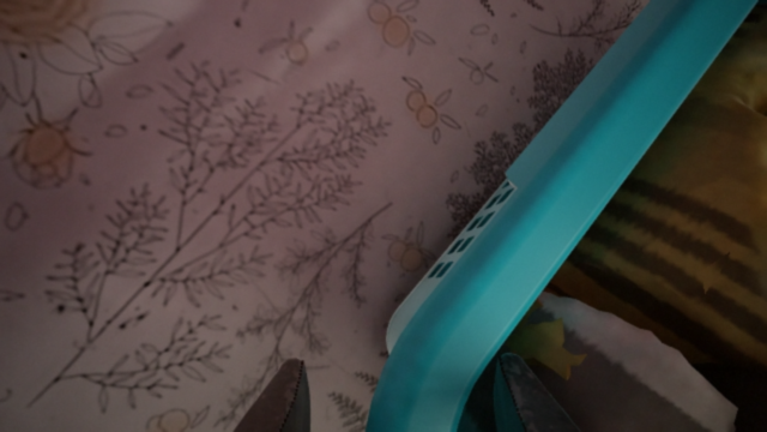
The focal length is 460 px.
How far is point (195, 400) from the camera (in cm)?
16.3
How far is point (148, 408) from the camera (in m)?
0.158
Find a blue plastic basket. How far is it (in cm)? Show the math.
Position in the image: (581, 133)
Edges: (505, 172), (587, 231)
Size in pixels = √((587 − 505)² + (231 − 172)²) = 101 px
True size ≈ 2.2 cm
Distance = focal length × true size ÷ size in pixels = 460 × 2.2 ÷ 101 = 10.0 cm
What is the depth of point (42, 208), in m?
0.147
